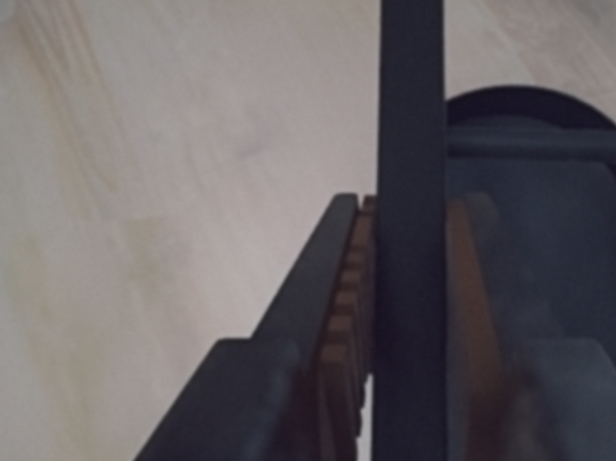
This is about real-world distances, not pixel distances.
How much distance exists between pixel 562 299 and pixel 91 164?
0.321 meters

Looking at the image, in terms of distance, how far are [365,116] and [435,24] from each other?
233 millimetres

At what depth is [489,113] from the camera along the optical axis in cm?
26.0

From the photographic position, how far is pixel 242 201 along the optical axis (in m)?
0.299

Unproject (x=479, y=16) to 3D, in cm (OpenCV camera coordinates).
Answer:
(13.0, -16.0, 29.7)

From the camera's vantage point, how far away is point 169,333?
0.285 metres

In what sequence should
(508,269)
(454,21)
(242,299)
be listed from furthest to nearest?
(454,21), (242,299), (508,269)

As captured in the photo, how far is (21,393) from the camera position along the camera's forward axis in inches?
11.68

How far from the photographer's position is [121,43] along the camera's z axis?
1.183ft

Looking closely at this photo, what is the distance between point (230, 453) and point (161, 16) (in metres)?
0.388

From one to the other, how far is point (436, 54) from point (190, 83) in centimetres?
29.7

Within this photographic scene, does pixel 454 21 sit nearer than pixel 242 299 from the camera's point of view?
No

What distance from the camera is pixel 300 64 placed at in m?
0.320

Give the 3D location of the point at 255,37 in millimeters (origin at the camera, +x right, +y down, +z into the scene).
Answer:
(-31, -142, 336)

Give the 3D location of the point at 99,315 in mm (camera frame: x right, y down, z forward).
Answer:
(-120, 54, 300)

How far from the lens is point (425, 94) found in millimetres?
65

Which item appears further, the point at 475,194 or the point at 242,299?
the point at 242,299

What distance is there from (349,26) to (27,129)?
0.236m

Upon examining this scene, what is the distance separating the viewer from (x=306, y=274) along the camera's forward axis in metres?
0.050

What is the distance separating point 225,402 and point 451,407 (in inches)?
8.87

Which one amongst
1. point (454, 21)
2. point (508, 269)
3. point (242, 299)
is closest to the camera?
point (508, 269)

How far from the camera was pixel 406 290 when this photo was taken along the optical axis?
0.058 metres

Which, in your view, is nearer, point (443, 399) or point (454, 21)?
point (443, 399)
